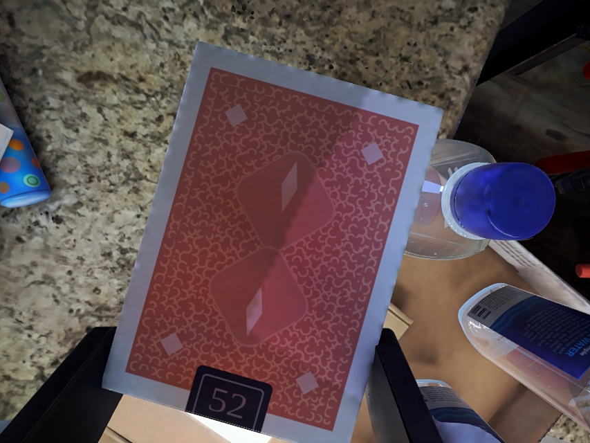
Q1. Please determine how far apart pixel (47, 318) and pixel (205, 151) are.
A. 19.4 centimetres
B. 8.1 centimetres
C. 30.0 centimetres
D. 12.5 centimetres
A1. C.

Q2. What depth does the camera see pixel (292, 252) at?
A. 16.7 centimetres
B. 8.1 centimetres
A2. B.

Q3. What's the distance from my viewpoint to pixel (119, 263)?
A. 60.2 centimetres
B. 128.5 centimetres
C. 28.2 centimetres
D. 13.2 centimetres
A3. C.

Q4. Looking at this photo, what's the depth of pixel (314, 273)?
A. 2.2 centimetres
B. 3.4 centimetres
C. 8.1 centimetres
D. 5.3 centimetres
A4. C.

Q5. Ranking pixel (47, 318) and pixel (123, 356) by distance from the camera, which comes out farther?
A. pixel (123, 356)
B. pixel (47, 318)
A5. B.

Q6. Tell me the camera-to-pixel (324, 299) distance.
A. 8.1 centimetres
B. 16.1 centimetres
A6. A.

